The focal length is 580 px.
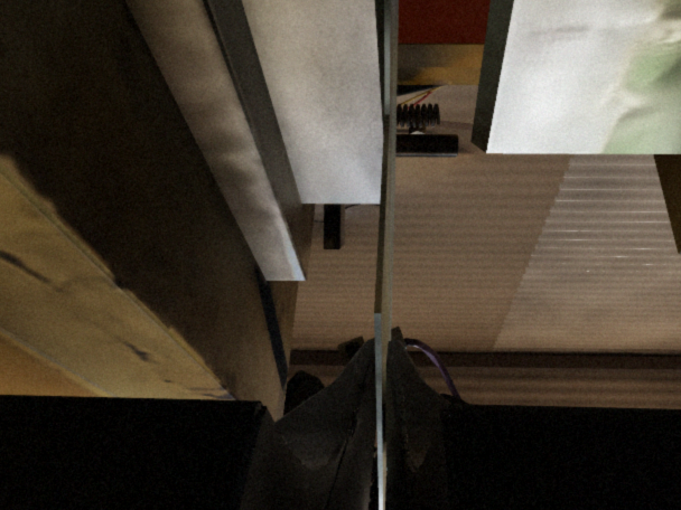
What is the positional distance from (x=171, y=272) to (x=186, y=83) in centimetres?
6.4

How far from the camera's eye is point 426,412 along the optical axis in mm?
91

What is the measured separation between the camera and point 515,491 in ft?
0.10

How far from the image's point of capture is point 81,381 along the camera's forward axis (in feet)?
0.86

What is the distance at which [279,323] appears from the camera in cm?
36.9

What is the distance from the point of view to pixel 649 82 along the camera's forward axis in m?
0.24

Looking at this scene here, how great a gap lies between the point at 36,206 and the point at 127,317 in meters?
0.06

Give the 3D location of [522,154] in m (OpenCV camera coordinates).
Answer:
(0.595, -0.327, 1.834)

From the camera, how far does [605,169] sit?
1874mm

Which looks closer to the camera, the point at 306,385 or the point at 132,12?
the point at 132,12

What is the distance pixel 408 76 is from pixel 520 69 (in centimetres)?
20.2

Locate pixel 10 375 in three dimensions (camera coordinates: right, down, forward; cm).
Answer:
(-13.4, 4.9, 25.8)

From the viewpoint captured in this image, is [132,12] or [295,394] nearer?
[132,12]

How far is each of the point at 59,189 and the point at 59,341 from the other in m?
0.09

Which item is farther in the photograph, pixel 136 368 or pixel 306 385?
pixel 306 385

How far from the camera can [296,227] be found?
0.30 meters

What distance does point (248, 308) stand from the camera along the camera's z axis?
0.30 m

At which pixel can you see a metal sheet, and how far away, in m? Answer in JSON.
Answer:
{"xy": [380, 369], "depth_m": 0.085}
